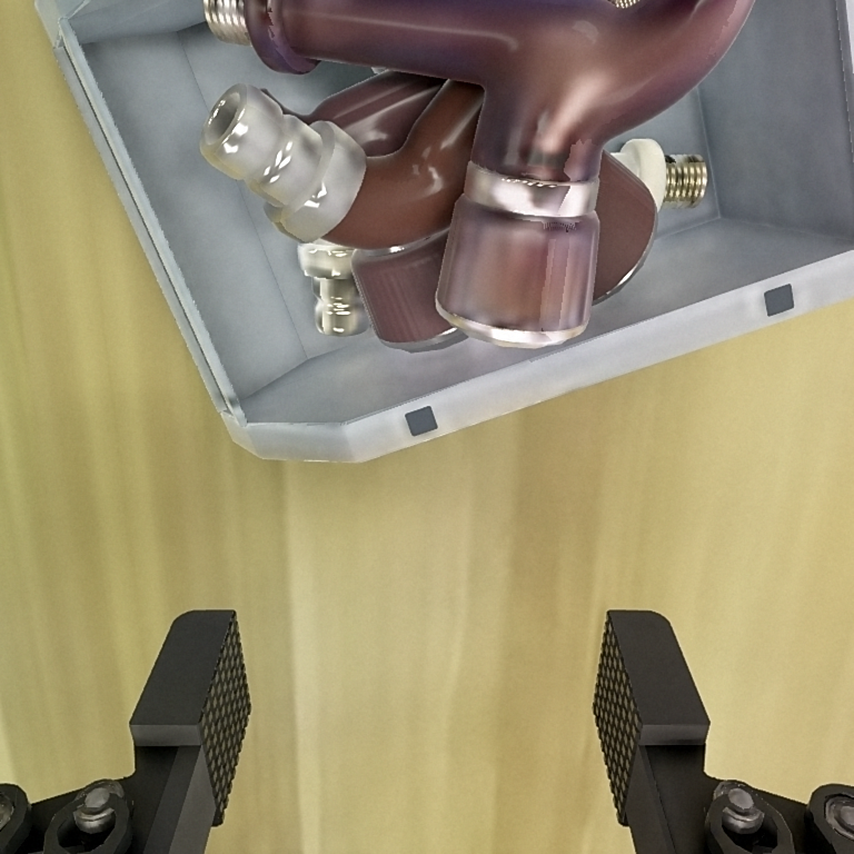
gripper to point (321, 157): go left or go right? left
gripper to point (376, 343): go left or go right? left
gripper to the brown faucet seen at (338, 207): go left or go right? left
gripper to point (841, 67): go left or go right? right
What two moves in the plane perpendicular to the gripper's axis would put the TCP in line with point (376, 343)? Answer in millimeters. left 15 millimeters, then down 15 millimeters
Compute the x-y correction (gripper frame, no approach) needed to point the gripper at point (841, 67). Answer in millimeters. right 90 millimeters, then up 66 millimeters
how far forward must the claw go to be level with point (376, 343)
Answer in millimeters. roughly 151 millimeters
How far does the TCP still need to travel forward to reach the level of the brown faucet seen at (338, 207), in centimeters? roughly 8.8 centimeters
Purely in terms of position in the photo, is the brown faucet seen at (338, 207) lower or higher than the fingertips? higher
